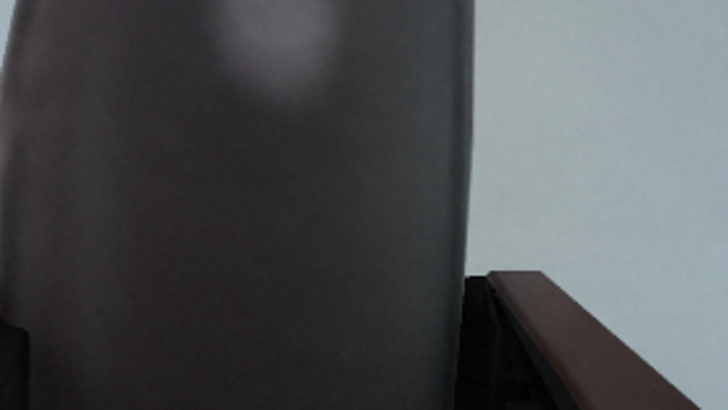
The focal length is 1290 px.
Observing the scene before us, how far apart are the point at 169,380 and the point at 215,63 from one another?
0.068ft

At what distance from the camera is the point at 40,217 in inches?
3.25

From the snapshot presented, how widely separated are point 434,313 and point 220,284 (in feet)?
0.048

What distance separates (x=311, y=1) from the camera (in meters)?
0.086

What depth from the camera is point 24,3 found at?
0.281 ft

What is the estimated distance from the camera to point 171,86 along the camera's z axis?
83mm

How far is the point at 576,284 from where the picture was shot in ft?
0.611

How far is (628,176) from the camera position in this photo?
18.8 cm

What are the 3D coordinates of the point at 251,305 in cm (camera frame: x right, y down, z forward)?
(-0.7, 0.6, 8.2)

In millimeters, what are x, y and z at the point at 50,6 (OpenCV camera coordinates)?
(-21, -13, 84)

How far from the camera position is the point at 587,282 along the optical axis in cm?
18.6

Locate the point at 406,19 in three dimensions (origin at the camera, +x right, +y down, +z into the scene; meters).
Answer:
(0.003, -0.012, 0.087)

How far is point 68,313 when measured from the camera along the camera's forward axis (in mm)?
81

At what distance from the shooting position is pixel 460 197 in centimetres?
8.9

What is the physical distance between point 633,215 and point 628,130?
0.040 ft

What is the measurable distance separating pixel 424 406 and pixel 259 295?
1.3cm

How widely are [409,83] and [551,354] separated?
20 mm
